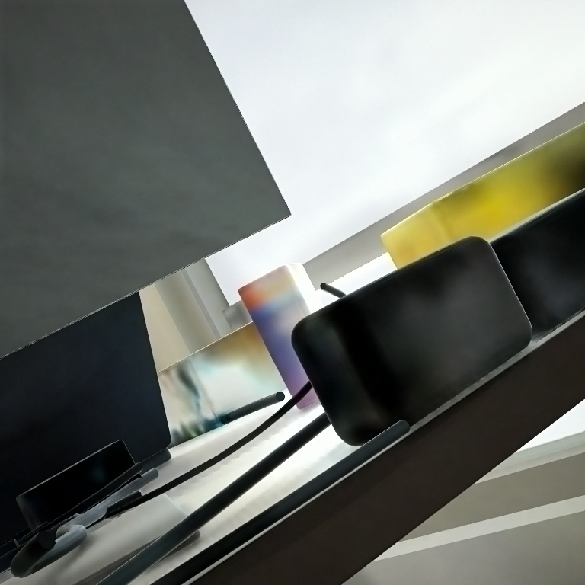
<question>Please report the distance between the lens and the point at (23, 211). Report lengths in m.</question>
<answer>0.493 m</answer>
<question>please estimate depth for the black rounded box located at (371, 330)
Report lengths in m.</question>
<answer>0.421 m</answer>
<question>Give me the difference in range between the point at (275, 404) and the point at (554, 309), the first being farther. Report lengths in m.</question>
<answer>0.450 m</answer>
